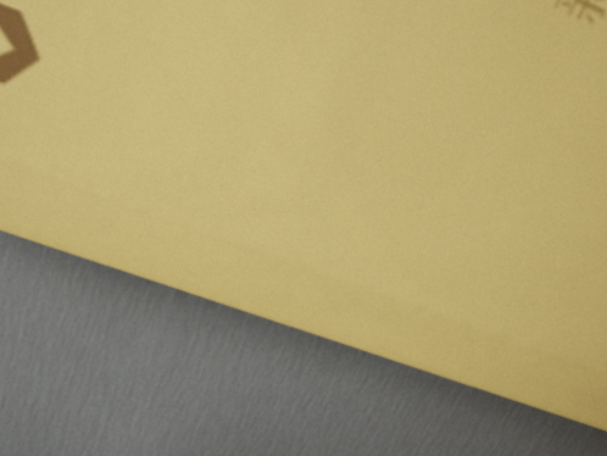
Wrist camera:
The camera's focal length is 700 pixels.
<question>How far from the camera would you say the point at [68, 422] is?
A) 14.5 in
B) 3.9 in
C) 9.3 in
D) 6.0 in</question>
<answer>D) 6.0 in</answer>
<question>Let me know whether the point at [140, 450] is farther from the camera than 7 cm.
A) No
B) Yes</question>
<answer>B) Yes</answer>
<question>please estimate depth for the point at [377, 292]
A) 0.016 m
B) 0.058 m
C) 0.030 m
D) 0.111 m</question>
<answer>D) 0.111 m</answer>
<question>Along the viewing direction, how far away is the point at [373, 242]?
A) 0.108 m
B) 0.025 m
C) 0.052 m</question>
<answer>A) 0.108 m</answer>
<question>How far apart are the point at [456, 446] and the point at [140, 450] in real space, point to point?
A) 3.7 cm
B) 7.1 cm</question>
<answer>B) 7.1 cm</answer>
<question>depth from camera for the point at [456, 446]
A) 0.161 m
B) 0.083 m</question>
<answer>A) 0.161 m</answer>
